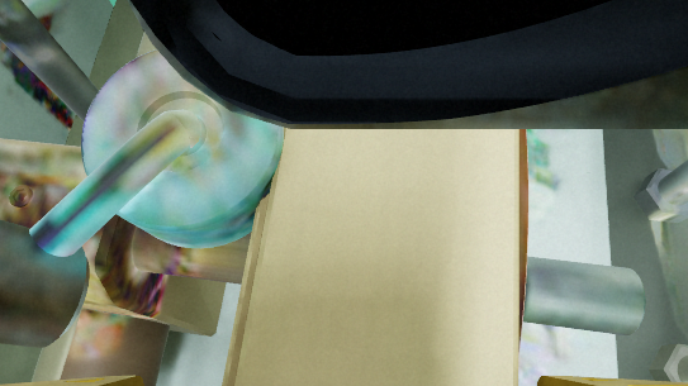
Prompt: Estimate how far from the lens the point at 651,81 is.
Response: 0.6 in

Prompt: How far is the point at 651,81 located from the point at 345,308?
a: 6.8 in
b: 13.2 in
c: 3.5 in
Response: c

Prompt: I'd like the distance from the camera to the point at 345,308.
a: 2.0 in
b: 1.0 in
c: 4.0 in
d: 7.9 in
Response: c

